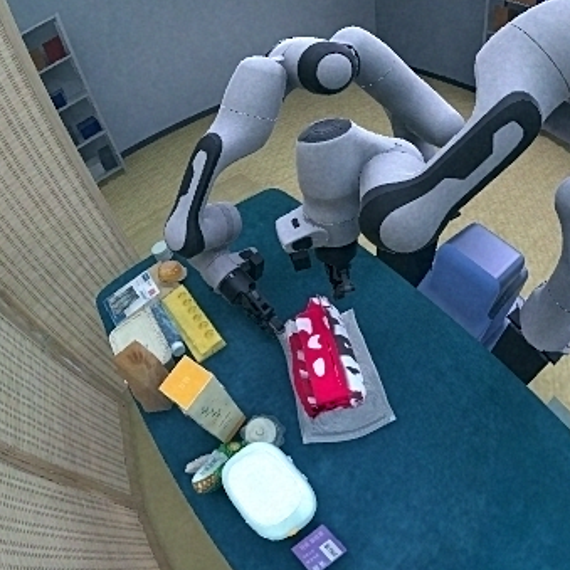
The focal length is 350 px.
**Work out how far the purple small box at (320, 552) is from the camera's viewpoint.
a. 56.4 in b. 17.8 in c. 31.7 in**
b

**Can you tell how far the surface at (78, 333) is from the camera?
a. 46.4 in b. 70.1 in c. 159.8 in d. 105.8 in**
a

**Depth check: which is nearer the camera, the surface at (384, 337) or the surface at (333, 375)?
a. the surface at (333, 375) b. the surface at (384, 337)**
a

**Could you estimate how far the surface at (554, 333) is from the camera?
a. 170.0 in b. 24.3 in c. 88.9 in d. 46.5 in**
b

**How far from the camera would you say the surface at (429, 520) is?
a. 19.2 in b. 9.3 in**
a

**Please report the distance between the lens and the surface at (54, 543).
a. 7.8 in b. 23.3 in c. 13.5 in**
b

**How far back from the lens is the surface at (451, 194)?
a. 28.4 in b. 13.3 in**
b

